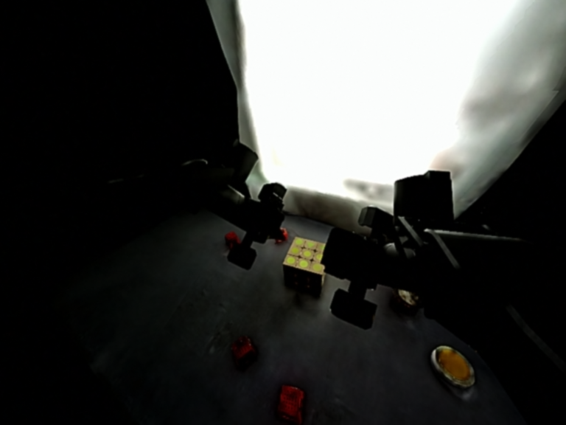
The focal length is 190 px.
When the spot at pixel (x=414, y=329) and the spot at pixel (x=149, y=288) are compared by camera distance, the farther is the spot at pixel (x=149, y=288).
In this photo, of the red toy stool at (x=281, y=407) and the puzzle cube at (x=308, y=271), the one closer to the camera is the red toy stool.
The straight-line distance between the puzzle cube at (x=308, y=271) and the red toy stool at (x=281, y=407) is 0.209 meters.
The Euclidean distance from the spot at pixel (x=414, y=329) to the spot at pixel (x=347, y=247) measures 0.277 meters.
